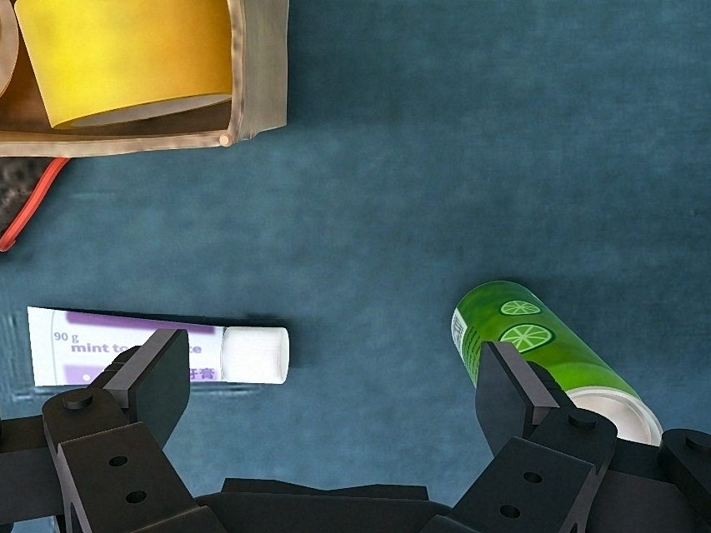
Query: Estimate how far from the lens point <44, 411> is.
1) 16cm 2) 26cm 3) 10cm
Result: 3
Query: Estimate how far from the lens point <207, 273> is.
1) 17cm 2) 69cm 3) 8cm 4) 34cm
Result: 4
Query: Estimate how far from the lens point <692, 487> is.
1) 9cm 2) 4cm
Result: 1
Query: Estimate how far from the lens point <688, 282> is.
1) 18cm 2) 65cm 3) 34cm 4) 121cm
Result: 3
Query: Estimate how far from the lens point <94, 445> is.
1) 13cm 2) 8cm 3) 33cm 4) 21cm
Result: 2
Query: Estimate how far from the lens point <220, 97> is.
1) 51cm 2) 29cm 3) 17cm 4) 90cm
Result: 2
Query: How far is point <563, 63> from where the picture was taken?
1) 31cm 2) 64cm
Result: 1
Query: In the actual world, point <563, 63> is how far from point <220, 97>?
1) 19cm 2) 11cm
Result: 1
